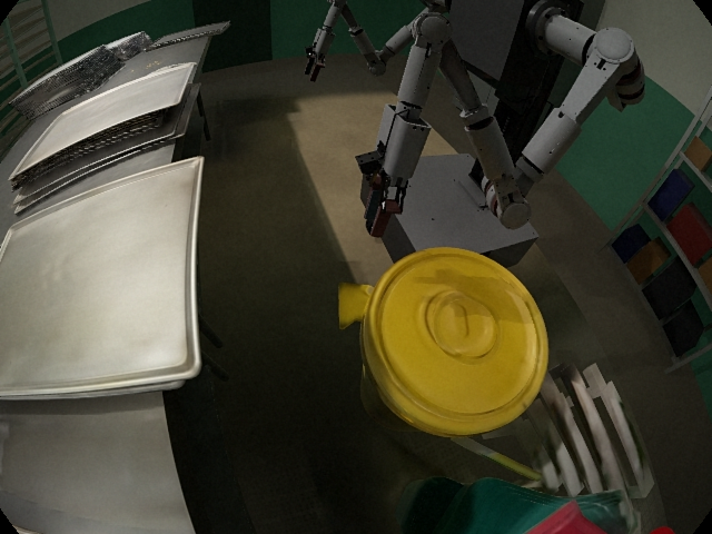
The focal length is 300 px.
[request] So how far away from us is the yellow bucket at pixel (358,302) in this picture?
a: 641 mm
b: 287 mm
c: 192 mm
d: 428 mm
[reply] a: 641 mm
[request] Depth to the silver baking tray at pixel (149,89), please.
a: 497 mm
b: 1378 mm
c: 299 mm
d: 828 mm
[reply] a: 497 mm
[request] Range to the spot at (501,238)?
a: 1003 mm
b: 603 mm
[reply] a: 1003 mm
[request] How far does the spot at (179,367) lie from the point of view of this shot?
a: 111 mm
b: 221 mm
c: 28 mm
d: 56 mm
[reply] b: 221 mm
